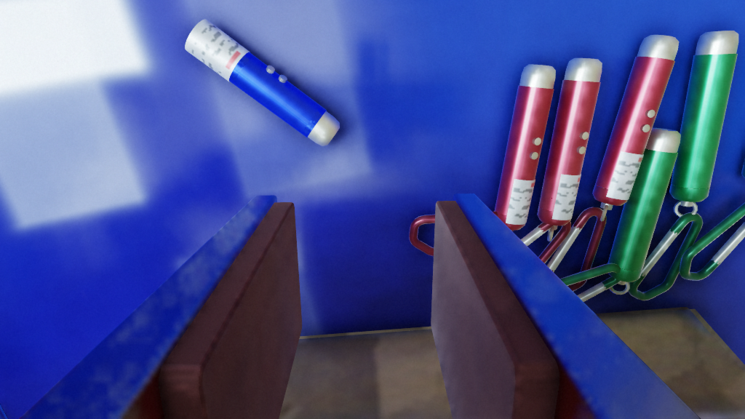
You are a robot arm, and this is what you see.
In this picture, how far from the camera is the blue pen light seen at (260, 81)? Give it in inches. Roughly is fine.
6 inches.
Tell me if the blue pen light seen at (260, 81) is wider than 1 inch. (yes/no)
No.
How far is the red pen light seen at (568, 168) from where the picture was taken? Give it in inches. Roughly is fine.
7 inches.
